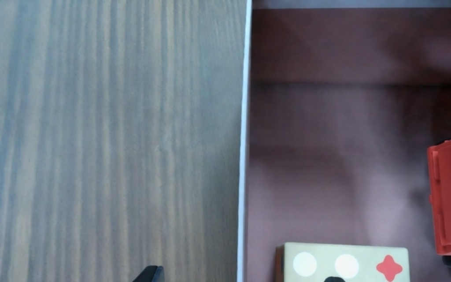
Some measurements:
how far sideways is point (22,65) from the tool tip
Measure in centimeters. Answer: Left 13.9 centimeters.
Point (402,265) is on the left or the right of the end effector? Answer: Right.
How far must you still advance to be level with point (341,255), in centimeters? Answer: Approx. 6.1 centimeters.
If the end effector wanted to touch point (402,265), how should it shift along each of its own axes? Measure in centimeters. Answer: Right 6.2 centimeters, then down 4.2 centimeters, then forward 5.9 centimeters.
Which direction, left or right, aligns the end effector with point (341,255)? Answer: Right.
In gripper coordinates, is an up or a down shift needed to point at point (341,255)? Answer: Down.
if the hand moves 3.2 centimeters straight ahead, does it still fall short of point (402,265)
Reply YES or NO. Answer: YES.
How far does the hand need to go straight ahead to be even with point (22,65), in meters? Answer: Approx. 0.168 meters.
